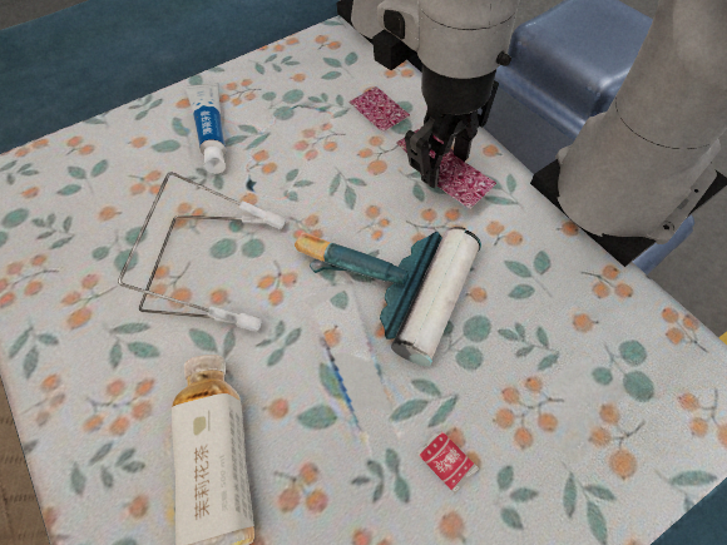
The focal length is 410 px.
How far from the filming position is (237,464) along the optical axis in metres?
0.404

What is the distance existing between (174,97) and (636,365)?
0.780 m

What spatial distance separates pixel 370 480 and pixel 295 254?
11.43 inches

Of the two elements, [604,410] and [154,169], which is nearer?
[604,410]

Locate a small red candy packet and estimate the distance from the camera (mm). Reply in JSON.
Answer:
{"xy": [463, 467], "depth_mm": 407}

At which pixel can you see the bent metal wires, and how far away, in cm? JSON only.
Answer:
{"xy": [256, 212], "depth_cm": 54.9}

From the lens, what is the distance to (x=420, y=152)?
0.454m

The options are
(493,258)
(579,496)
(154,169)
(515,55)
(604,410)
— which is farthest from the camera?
(515,55)

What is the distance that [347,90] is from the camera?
0.696 meters

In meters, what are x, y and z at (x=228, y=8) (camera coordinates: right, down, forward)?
(-0.248, -0.496, 0.828)

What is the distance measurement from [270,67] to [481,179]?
433mm

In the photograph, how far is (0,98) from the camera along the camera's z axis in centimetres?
74.4

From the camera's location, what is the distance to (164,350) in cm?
50.5

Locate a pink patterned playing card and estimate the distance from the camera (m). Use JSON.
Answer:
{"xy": [391, 112], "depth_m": 0.660}

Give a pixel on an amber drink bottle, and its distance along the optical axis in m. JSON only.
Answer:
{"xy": [211, 486], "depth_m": 0.381}

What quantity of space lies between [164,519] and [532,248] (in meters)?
0.515

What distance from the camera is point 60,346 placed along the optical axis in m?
0.519

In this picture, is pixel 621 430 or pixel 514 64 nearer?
pixel 621 430

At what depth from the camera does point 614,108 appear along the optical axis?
0.429 m

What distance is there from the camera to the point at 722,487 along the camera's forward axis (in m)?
0.381

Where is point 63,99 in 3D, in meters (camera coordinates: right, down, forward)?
(-0.486, -0.280, 0.735)
